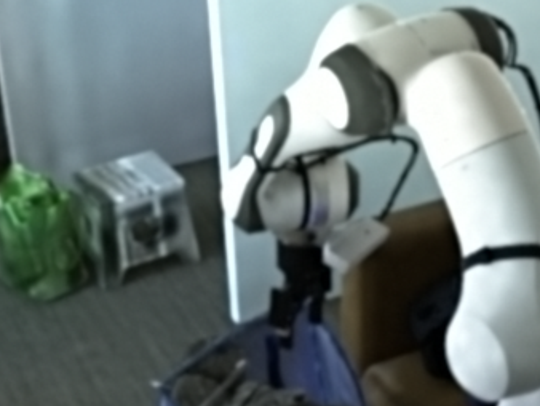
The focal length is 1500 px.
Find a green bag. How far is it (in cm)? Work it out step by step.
Position in the image: (31, 251)
Endpoints: (10, 166), (54, 297)
Span in the image = sqrt((54 - 10)**2 + (297 - 166)**2) = 138 px
True span ~ 35.3 cm
Depth = focal length * true span / span in the image = 1500 * 35.3 / 138 = 383.7 cm
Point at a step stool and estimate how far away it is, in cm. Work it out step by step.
Position in the image: (109, 206)
Endpoints: (116, 161), (144, 260)
Span in the image = sqrt((144 - 116)**2 + (260 - 161)**2) = 103 px
True span ~ 26.3 cm
Depth = focal length * true span / span in the image = 1500 * 26.3 / 103 = 383.0 cm
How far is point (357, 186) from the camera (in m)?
2.006
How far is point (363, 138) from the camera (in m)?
1.835
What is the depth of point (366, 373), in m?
2.648
